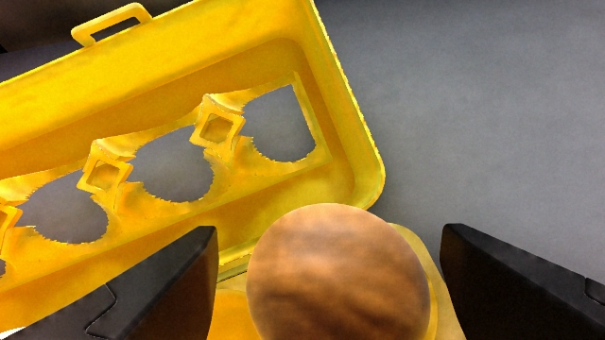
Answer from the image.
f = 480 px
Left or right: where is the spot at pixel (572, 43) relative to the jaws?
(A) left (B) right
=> B
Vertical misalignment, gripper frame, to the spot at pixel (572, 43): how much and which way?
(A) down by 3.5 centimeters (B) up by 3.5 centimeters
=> B
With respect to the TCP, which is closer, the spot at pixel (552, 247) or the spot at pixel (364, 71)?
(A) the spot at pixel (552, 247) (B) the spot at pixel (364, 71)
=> A
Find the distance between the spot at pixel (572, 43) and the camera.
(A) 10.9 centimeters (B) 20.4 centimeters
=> B
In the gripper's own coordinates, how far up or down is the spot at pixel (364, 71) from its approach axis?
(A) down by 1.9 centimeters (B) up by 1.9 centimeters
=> B
